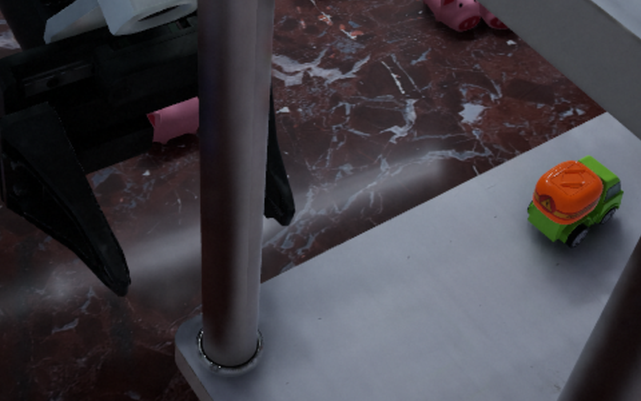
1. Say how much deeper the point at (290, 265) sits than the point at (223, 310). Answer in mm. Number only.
154
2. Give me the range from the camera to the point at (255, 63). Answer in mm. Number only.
311
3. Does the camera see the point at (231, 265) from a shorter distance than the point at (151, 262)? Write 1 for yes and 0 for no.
1
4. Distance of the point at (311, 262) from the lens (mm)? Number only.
477
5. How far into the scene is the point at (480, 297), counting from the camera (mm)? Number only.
473
